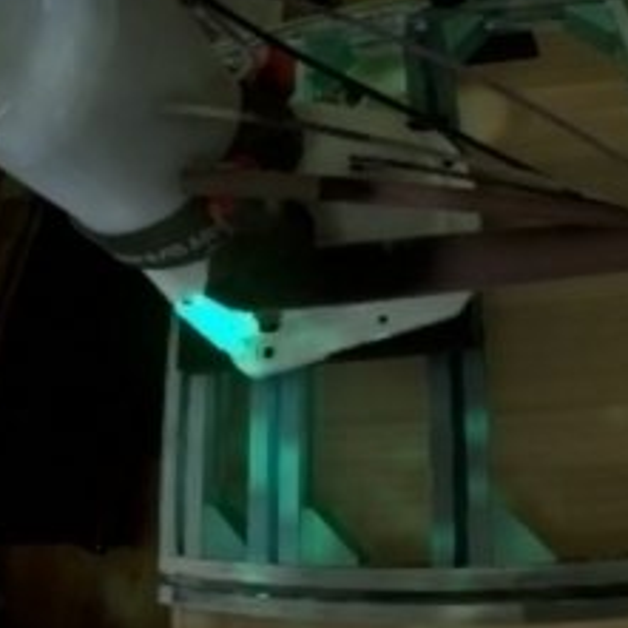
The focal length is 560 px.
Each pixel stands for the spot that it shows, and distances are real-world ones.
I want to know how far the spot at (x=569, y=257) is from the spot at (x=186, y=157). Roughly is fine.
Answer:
Roughly 7 in.
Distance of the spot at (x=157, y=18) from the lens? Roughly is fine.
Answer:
Roughly 8 in.
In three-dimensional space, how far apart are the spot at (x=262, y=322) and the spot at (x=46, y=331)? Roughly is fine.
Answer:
Roughly 30 in.
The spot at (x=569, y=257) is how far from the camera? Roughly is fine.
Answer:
Roughly 10 in.
